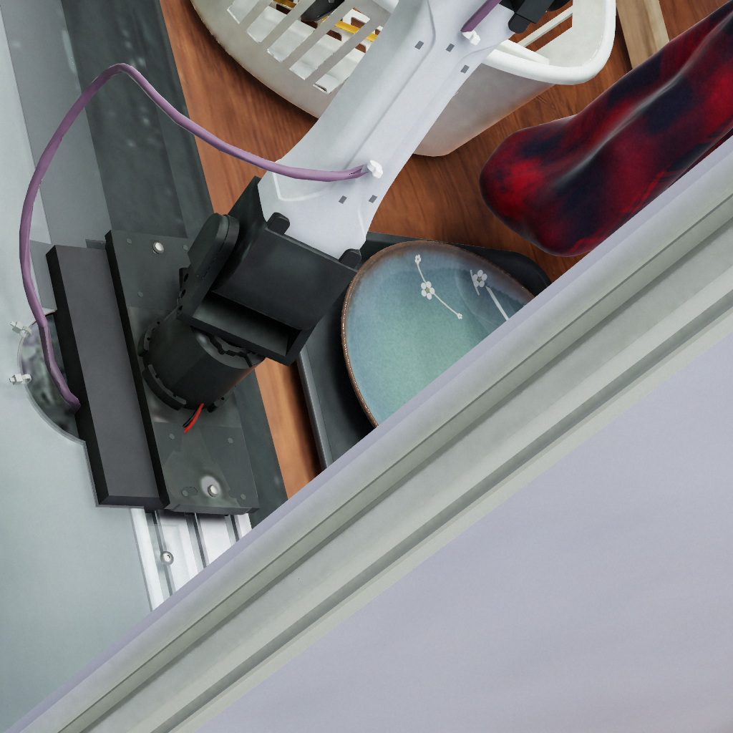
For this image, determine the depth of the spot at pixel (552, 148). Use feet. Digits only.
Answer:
6.3
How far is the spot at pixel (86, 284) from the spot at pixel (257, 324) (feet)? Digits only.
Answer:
0.4
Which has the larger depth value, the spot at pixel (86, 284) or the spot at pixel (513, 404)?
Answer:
spot at pixel (86, 284)
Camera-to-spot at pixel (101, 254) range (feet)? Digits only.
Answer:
5.9
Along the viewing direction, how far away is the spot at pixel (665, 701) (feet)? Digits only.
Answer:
5.4
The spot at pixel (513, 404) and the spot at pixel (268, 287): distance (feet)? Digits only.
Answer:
2.0
